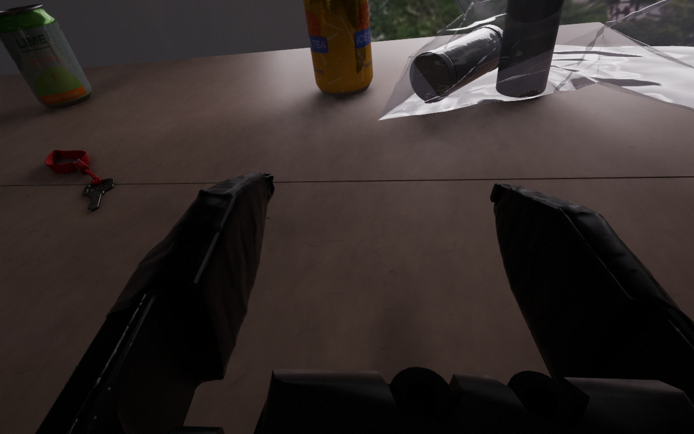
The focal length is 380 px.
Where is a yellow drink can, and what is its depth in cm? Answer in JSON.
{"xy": [351, 34], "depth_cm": 37.4}
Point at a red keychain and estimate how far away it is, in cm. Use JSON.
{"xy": [95, 201], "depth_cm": 29.1}
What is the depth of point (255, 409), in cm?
14.9
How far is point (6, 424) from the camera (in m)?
0.156
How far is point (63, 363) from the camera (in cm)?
17.7
